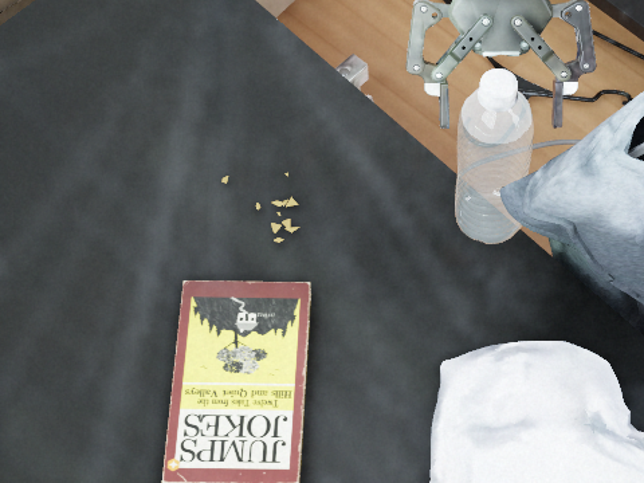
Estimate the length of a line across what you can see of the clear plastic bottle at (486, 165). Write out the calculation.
Real size ≈ 5.9 cm
Edge pixels: (457, 164), (529, 167)
Size in the image = √((529 − 457)² + (167 − 164)²) = 72 px
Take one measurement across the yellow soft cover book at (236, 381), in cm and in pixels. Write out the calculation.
Real size ≈ 10.7 cm
Edge pixels: (173, 378), (305, 386)
Size in the image = √((305 − 173)² + (386 − 378)²) = 132 px
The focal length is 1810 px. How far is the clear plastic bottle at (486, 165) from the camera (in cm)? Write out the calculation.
Depth = focal length × real size / size in the image = 1810 × 5.9 / 72 = 148.3 cm
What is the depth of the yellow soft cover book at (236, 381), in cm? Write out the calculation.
Depth = focal length × real size / size in the image = 1810 × 10.7 / 132 = 146.7 cm
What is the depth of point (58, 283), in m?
1.525
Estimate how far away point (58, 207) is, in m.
1.568
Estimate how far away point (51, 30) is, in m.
1.675
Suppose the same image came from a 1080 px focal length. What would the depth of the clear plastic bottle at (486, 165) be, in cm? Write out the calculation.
Depth = focal length × real size / size in the image = 1080 × 5.9 / 72 = 88.5 cm
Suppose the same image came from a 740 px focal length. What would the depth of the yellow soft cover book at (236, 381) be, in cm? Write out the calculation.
Depth = focal length × real size / size in the image = 740 × 10.7 / 132 = 60.0 cm
